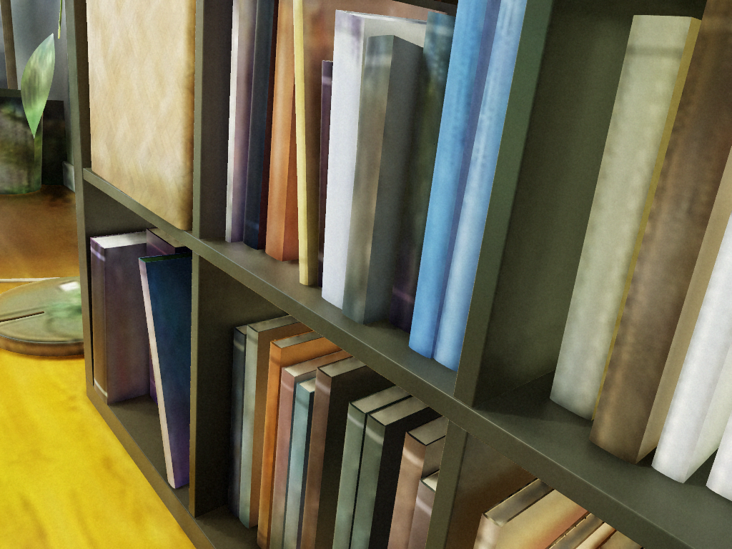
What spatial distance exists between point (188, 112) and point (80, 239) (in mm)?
414

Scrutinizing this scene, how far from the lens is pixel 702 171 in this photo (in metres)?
0.28

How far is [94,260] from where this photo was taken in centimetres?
86.3

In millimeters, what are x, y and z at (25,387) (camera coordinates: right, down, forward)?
(-569, 189, 996)

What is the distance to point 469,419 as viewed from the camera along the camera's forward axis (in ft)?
1.17

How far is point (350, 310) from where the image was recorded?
45.5 cm

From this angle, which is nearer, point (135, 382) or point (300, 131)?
point (300, 131)

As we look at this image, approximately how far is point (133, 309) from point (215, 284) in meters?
0.33

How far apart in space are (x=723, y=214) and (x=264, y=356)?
463 mm

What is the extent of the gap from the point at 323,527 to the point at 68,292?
0.94 meters

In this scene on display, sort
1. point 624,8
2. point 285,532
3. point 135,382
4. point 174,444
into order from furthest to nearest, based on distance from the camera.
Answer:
point 135,382
point 174,444
point 285,532
point 624,8

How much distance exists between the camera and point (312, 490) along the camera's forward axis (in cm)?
59.0

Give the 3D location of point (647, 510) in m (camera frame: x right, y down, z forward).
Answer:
(0.136, 0.114, 0.288)

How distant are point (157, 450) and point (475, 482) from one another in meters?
0.57

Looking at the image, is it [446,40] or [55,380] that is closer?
[446,40]

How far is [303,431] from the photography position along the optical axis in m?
0.58

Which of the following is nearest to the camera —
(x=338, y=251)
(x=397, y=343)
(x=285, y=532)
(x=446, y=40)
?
(x=446, y=40)

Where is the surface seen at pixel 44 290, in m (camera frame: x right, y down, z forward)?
(-0.695, 0.035, 1.289)

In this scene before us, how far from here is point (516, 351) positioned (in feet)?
1.21

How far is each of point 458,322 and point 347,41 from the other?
210 millimetres

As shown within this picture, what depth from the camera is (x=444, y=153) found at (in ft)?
1.23

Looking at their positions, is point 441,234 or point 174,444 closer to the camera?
point 441,234

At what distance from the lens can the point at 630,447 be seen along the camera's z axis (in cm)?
32.0
